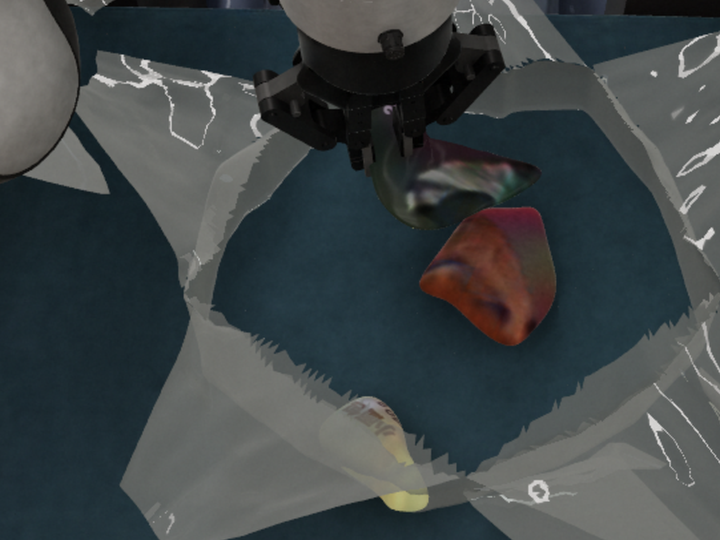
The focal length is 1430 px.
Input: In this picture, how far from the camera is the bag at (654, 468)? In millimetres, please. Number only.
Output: 786
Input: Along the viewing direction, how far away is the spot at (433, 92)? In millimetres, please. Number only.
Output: 766
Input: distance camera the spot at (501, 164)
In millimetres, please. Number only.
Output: 794
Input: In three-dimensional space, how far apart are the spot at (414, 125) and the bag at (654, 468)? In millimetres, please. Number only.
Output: 231
